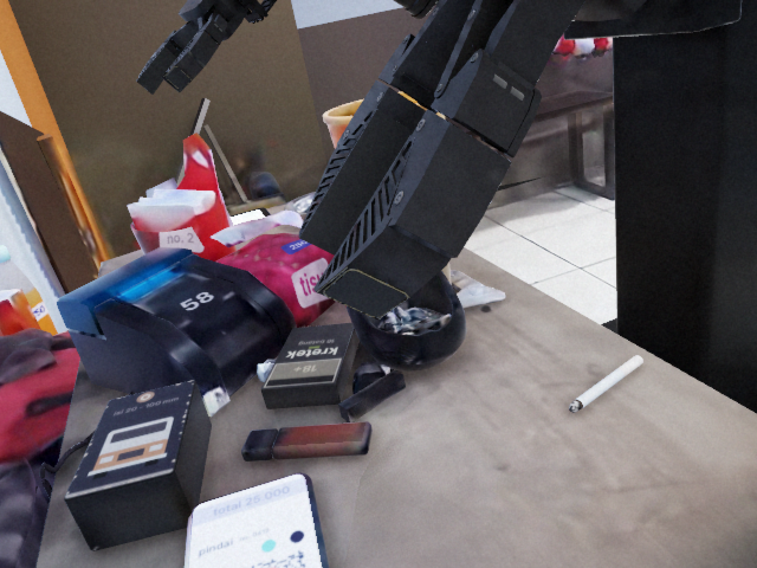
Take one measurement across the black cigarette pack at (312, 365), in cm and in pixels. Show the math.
Physical size ≈ 6.0 cm
Edge pixels: (272, 368), (352, 363)
Size in pixels = √((352 − 272)² + (368 − 363)²) = 80 px
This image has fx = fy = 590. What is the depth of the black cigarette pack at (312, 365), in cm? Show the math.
Distance from the camera = focal length × physical size / size in pixels = 590 × 6.0 / 80 = 44.2 cm
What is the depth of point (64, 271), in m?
1.667
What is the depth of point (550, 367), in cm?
40.4
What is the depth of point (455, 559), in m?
0.280
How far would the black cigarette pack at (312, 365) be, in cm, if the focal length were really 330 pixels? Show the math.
Distance from the camera = focal length × physical size / size in pixels = 330 × 6.0 / 80 = 24.8 cm
